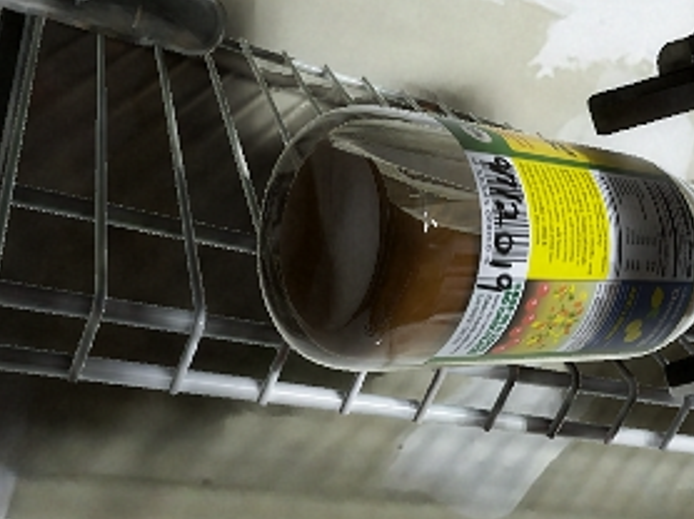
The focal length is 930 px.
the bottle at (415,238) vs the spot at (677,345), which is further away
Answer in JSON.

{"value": "spot at (677,345)"}

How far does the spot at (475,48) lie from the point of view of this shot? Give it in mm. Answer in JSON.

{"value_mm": 592}

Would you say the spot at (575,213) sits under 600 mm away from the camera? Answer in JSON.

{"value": true}

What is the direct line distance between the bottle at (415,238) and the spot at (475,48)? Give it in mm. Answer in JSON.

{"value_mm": 402}

